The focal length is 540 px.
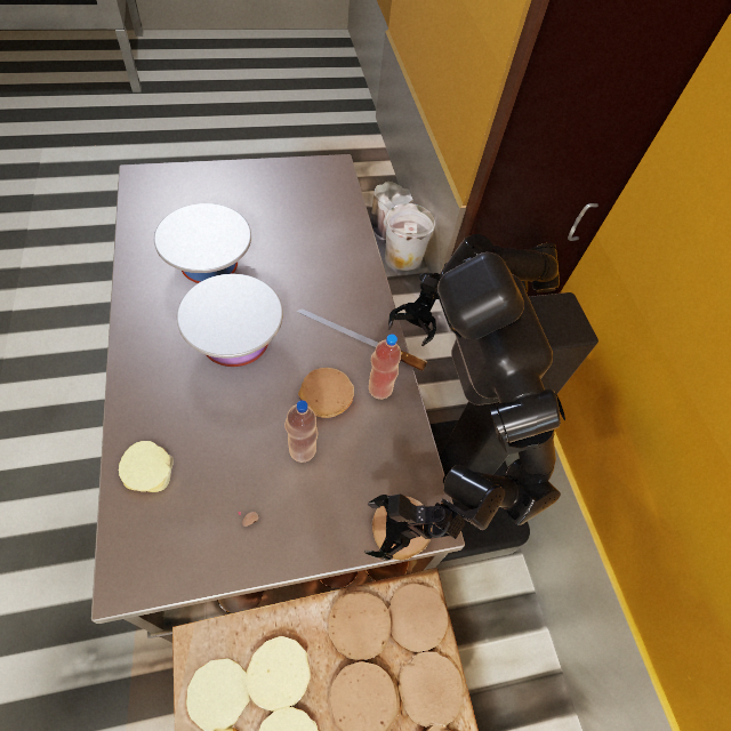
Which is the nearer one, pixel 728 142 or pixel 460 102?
pixel 728 142

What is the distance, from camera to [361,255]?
1.973 metres

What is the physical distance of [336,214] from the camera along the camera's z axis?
81.81 inches

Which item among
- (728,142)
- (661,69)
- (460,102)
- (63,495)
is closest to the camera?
(728,142)

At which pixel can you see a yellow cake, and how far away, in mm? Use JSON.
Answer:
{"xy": [266, 681], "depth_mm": 1284}

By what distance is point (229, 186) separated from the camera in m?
2.106

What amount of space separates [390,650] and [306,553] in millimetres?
323

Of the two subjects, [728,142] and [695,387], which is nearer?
[728,142]

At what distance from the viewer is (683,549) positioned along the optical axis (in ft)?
4.628

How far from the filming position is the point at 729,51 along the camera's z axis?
3.659 ft

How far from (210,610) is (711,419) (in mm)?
1548

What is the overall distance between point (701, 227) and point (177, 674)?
162.4 cm

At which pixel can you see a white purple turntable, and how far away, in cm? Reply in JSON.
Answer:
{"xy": [254, 314], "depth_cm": 161.8}

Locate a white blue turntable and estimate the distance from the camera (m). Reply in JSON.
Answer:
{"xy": [199, 257], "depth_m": 1.720}

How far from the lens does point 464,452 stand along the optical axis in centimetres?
184.5

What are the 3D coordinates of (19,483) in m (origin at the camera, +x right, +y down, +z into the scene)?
(-1.489, 0.509, 2.316)

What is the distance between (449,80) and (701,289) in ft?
6.061

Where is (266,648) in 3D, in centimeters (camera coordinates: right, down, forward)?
(-24.2, 69.4, 131.9)

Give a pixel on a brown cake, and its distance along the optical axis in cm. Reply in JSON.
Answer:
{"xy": [366, 687], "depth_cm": 129.4}

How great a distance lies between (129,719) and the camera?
1.906 metres

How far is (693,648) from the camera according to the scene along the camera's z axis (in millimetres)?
1415
